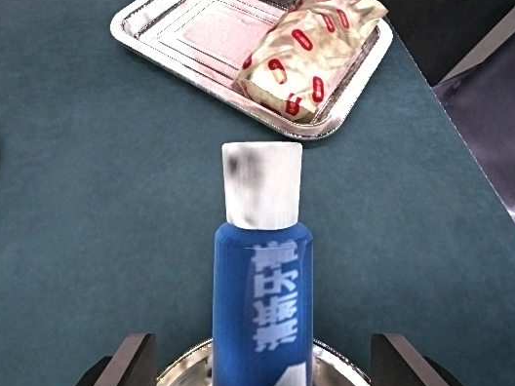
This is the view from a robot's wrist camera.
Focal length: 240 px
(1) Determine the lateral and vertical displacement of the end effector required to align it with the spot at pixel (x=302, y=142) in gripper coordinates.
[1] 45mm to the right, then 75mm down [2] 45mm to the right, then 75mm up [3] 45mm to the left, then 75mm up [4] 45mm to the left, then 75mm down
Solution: 2
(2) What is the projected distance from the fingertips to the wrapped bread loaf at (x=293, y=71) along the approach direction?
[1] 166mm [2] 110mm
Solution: 2
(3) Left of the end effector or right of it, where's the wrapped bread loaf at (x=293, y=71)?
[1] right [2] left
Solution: 1
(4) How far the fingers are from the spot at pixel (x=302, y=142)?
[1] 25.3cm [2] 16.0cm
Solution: 2
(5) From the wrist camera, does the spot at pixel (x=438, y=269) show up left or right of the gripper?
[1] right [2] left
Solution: 1
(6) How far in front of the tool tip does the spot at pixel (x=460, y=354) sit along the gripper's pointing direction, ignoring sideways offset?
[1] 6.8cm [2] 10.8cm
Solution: 1
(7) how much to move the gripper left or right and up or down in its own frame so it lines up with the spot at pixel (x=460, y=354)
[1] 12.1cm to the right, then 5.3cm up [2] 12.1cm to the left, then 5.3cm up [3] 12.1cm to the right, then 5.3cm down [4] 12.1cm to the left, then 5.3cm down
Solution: 3
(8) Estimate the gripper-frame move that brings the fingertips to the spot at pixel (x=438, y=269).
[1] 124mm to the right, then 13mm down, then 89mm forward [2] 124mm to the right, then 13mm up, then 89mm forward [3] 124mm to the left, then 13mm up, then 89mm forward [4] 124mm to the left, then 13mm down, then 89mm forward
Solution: 1
